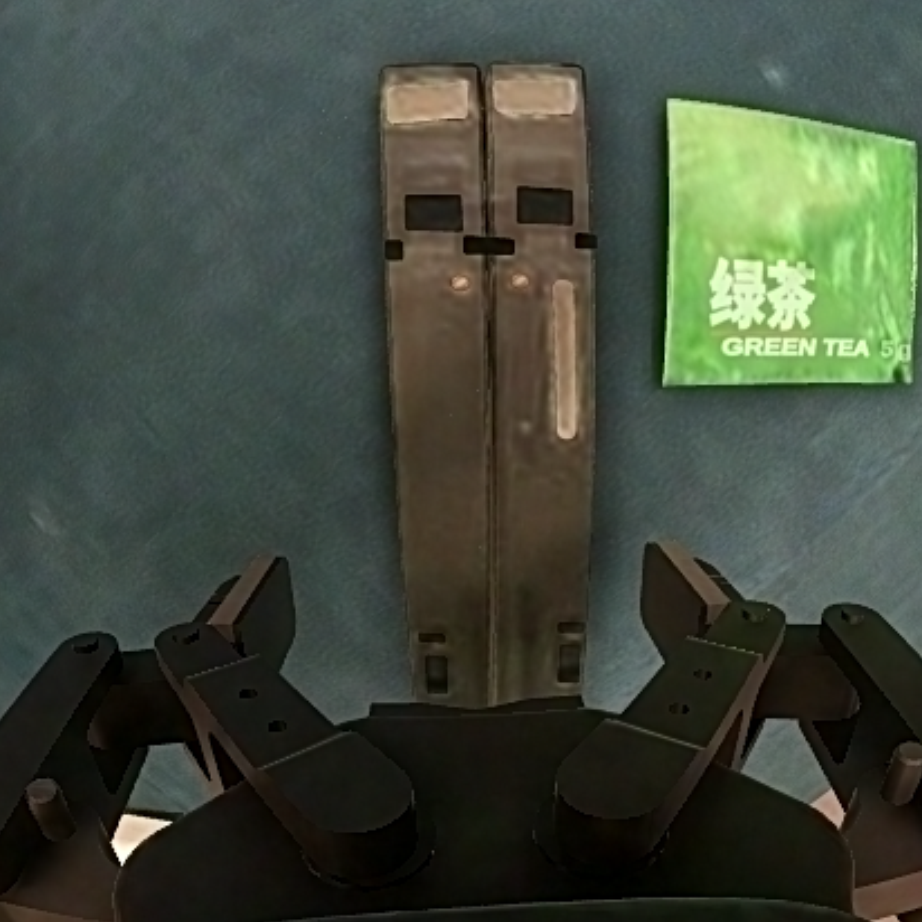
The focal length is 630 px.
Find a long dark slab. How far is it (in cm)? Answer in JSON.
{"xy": [480, 636], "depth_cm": 19.0}
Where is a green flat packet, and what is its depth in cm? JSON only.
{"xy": [795, 193], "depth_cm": 16.6}
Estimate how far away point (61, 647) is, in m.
0.092
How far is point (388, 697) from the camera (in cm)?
21.4
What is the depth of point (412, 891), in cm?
5.1
